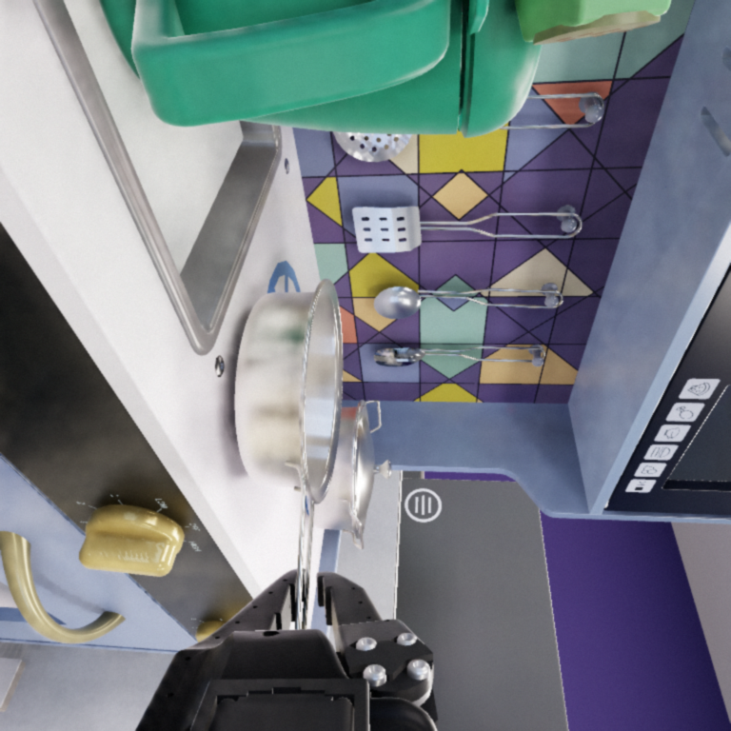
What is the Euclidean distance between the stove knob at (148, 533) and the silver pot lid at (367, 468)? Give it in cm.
18.9
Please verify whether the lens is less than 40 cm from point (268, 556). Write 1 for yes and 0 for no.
1
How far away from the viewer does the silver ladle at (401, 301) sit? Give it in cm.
40.6
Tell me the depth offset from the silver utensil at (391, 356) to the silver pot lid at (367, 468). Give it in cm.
-7.3
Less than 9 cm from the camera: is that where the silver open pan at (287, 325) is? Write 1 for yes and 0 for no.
0
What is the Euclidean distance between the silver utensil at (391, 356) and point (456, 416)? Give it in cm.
9.5
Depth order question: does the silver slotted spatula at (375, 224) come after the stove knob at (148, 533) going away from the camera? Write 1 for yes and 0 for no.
1
